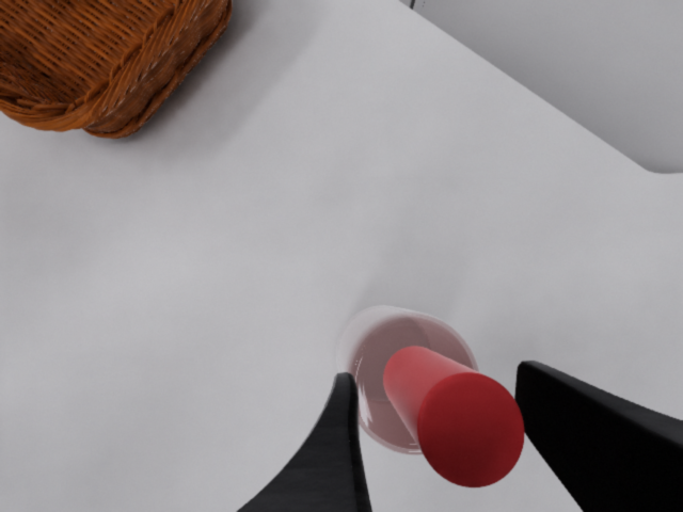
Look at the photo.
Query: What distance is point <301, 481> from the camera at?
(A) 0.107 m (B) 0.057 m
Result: (B)
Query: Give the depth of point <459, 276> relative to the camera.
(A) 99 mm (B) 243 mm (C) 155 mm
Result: (B)
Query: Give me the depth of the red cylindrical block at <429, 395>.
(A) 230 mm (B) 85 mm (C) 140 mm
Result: (B)
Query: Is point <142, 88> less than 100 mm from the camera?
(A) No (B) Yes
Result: (A)
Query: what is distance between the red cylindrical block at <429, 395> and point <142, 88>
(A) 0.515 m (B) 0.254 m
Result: (B)
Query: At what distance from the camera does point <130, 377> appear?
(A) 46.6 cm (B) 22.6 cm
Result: (B)
